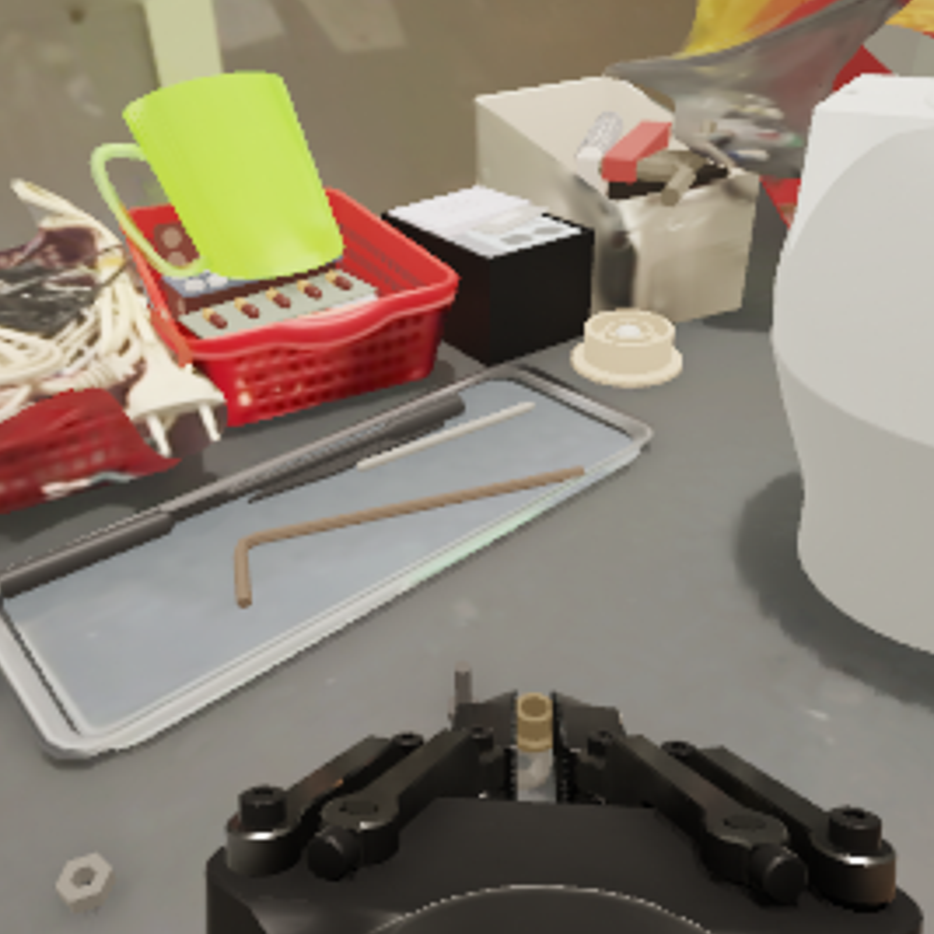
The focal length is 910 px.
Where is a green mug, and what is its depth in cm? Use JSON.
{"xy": [253, 211], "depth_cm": 43.7}
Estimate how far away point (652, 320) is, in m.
0.441
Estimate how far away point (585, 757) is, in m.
0.165
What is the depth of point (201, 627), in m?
0.292
